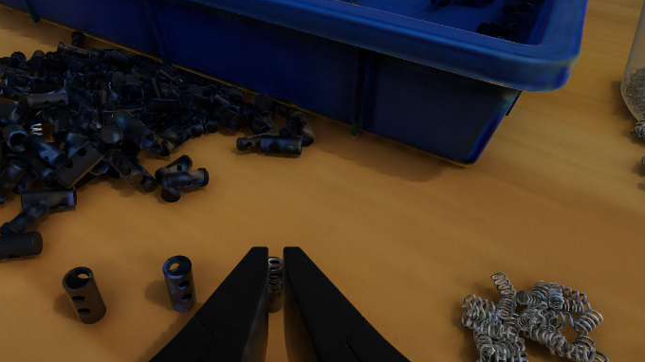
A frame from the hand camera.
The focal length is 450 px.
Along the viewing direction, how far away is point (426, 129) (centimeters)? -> The depth is 19.4 centimeters.
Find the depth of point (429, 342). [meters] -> That's 0.140 meters.
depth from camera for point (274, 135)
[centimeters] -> Roughly 19.4 centimeters from the viewpoint.
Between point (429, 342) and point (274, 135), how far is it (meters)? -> About 0.101 meters apart.
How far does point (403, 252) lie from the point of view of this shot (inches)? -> Roughly 6.5 inches from the viewpoint.
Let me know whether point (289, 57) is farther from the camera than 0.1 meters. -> yes
